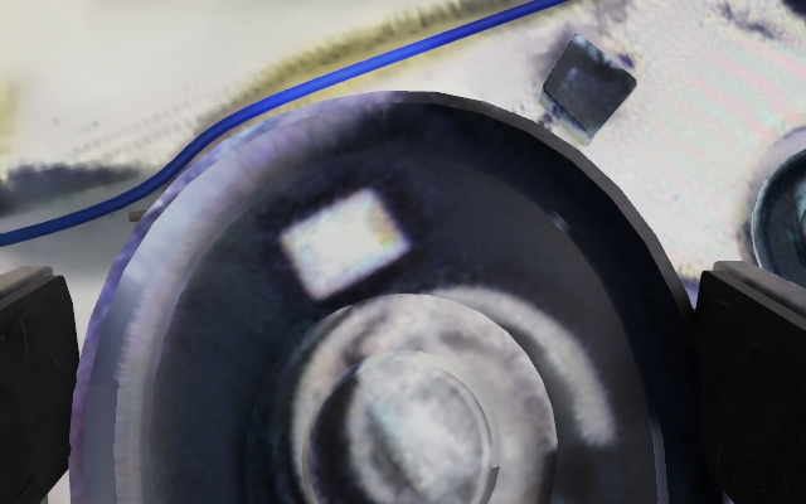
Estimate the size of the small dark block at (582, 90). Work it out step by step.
Real span ≈ 2.9 cm
Opposite edges: (558, 121), (609, 57)
Apparent span = √((609 − 558)² + (121 − 57)²) = 82 px
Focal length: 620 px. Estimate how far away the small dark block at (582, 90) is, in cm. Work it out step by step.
Depth = focal length × real span ÷ apparent span = 620 × 2.9 ÷ 82 = 21.9 cm
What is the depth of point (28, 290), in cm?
7.1
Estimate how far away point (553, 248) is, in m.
0.09
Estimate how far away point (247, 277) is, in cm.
8.7
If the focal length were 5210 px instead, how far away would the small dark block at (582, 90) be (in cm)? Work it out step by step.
Depth = focal length × real span ÷ apparent span = 5210 × 2.9 ÷ 82 = 184.3 cm
